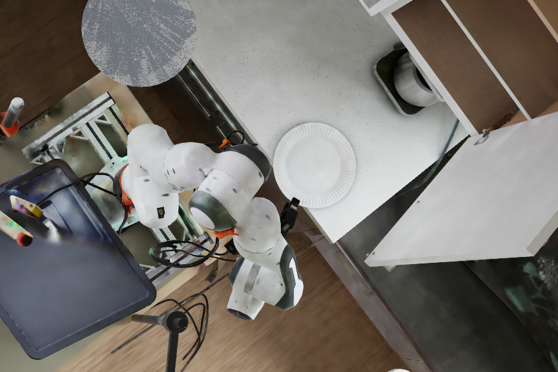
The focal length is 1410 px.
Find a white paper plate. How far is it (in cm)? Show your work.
Pixel: (325, 168)
Opposite edges: (314, 122), (314, 207)
Size in pixels = 207 - 122 = 85 px
Physical size ≈ 22.6 cm
Distance = focal length · physical size / size in pixels = 1410 · 22.6 / 85 = 374.9 cm
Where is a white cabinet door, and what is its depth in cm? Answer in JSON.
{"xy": [453, 223], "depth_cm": 284.7}
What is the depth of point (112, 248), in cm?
358.0
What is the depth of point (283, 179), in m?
3.712
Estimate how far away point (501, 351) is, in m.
4.227
